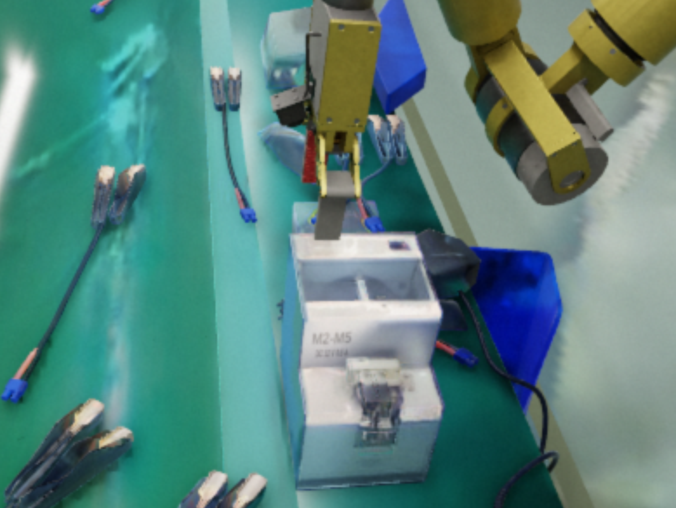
What's the distance from my viewpoint to point <377, 336>? [centimetres] -> Approx. 76.7 centimeters.
Point <662, 44>: less than 41 centimeters from camera? Yes or no? -> No.
Checking: how far is point <379, 348> from my camera right now? [centimetres] -> Approx. 77.7 centimeters.
